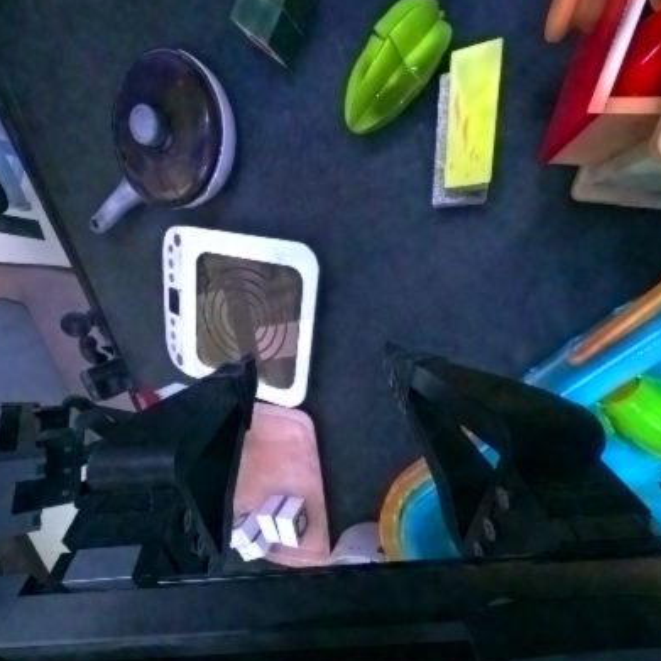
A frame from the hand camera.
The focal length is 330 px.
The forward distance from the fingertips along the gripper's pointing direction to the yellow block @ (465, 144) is 126 mm.
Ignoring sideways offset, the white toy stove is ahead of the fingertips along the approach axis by 158 mm.
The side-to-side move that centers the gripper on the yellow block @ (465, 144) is 99 mm to the right.
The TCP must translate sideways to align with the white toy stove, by 59 mm to the left.
